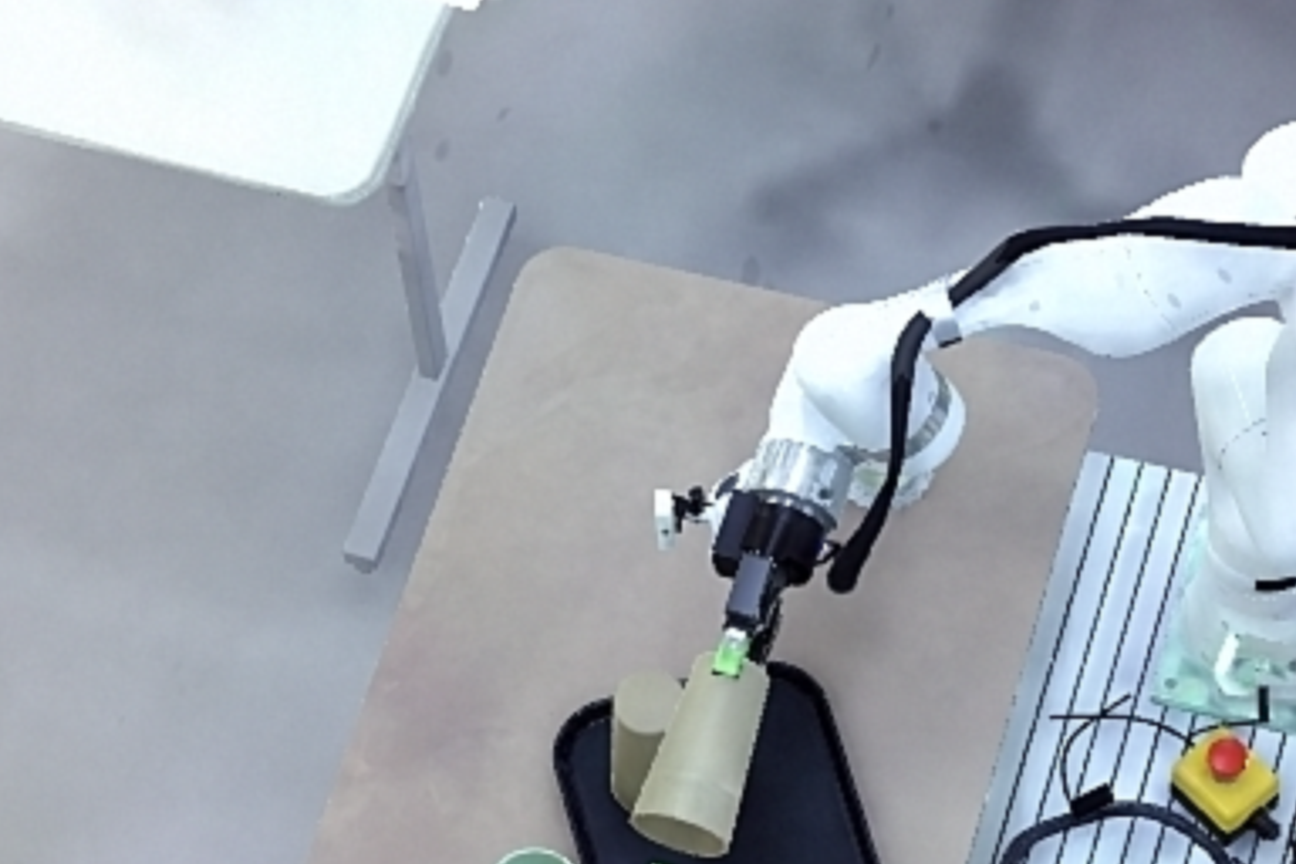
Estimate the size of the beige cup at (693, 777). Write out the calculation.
Real span ≈ 15.8 cm
Edge pixels: (675, 850), (719, 675)
Span in the image = √((719 − 675)² + (850 − 675)²) = 180 px
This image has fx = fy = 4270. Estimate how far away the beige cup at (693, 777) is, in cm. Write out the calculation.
Depth = focal length × real span / span in the image = 4270 × 15.8 / 180 = 374.8 cm
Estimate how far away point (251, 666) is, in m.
5.142
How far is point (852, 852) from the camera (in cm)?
399.1
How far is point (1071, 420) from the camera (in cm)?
420.2
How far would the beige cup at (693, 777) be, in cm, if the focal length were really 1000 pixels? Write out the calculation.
Depth = focal length × real span / span in the image = 1000 × 15.8 / 180 = 87.8 cm
